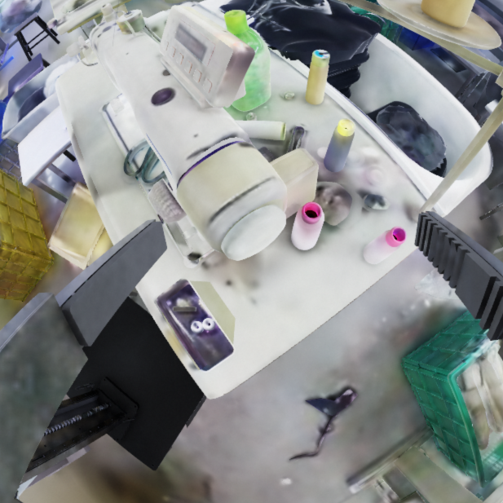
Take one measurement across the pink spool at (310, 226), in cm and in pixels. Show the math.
Actual size: about 3.8 cm
Endpoints: (294, 221), (321, 230)
Size in the image = sqrt((321 - 294)^2 + (230 - 221)^2) = 28 px
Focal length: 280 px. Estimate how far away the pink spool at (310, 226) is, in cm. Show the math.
Depth = focal length * actual size / size in the image = 280 * 3.8 / 28 = 38.0 cm
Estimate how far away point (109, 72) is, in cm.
31.4
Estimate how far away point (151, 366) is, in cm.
83.6
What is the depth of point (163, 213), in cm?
30.1
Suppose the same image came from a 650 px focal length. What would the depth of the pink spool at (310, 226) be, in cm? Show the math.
Depth = focal length * actual size / size in the image = 650 * 3.8 / 28 = 88.2 cm
